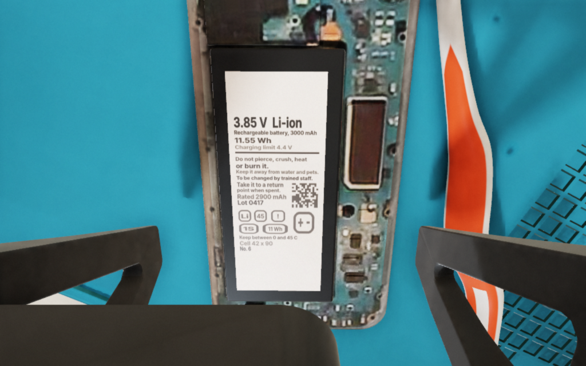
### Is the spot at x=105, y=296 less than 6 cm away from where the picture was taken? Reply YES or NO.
NO

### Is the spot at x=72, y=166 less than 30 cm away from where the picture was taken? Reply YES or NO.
YES

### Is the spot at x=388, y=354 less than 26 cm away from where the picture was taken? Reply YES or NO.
YES

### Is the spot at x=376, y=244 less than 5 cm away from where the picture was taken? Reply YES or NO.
NO

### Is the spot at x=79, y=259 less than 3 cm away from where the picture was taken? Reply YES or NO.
NO

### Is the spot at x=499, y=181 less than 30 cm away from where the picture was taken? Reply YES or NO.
YES

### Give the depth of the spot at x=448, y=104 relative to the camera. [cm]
10.8 cm

